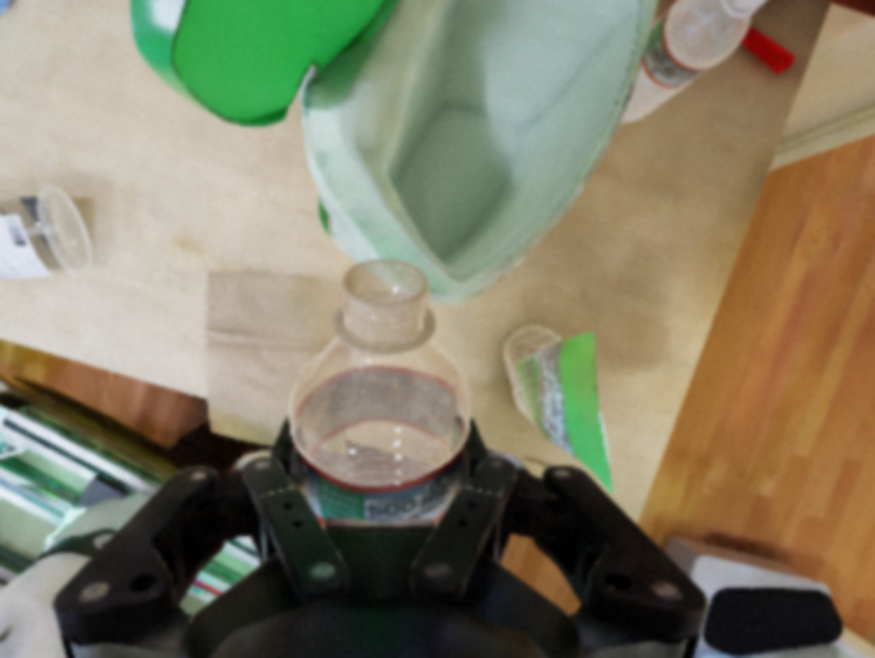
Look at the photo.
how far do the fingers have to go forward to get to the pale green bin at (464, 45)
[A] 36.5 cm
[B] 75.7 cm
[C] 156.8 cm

A

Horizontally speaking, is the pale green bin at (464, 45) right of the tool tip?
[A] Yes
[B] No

A

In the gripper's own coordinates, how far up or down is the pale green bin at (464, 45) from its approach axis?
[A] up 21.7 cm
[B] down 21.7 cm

A

